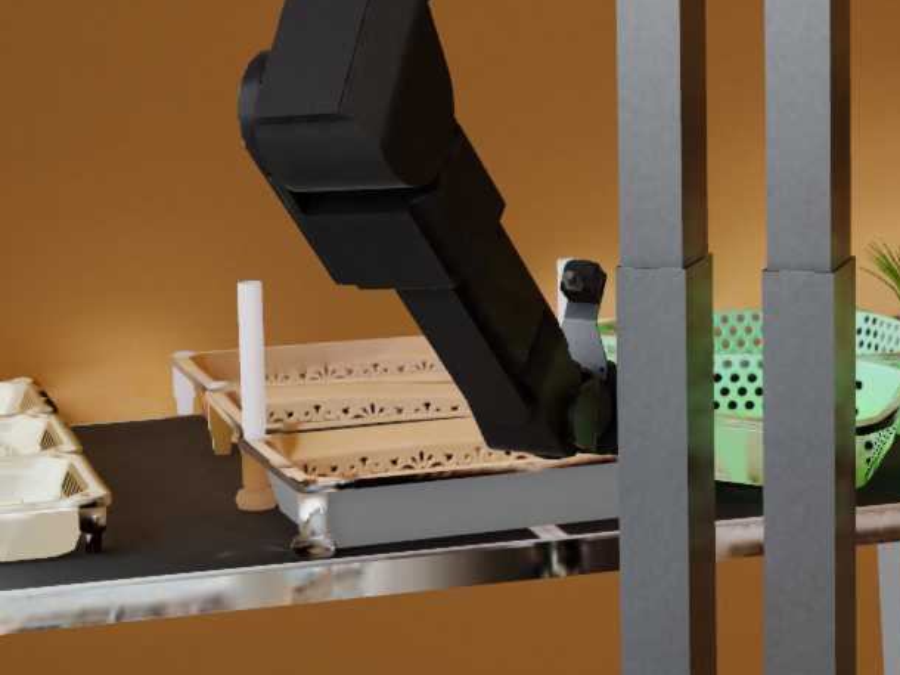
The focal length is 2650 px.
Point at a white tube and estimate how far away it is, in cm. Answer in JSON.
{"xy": [255, 365], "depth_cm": 208.9}
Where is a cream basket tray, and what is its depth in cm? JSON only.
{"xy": [58, 440], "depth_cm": 218.3}
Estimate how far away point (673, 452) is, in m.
1.673
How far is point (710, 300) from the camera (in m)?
1.722
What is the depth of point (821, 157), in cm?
162.3
